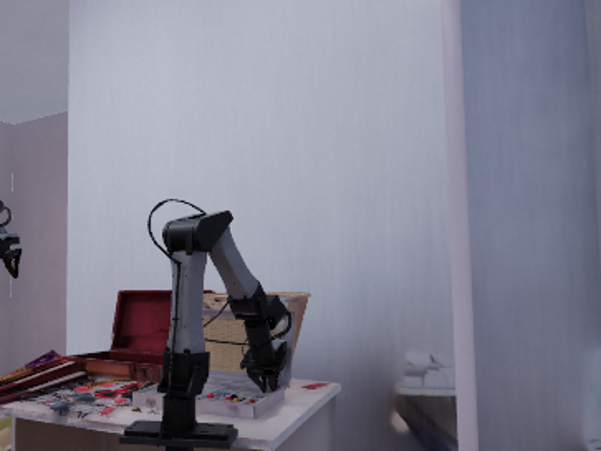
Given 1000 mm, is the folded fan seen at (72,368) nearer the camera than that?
no

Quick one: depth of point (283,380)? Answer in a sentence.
Seen from the camera, point (283,380) lies at a depth of 1266 mm.

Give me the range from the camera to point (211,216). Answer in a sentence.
The depth of point (211,216) is 977 mm.

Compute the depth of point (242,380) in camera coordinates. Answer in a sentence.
From where the picture was taken, point (242,380) is about 1296 mm away.

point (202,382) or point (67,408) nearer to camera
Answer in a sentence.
Between point (202,382) and point (67,408), the one closer to the camera is point (202,382).

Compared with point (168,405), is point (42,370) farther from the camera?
yes

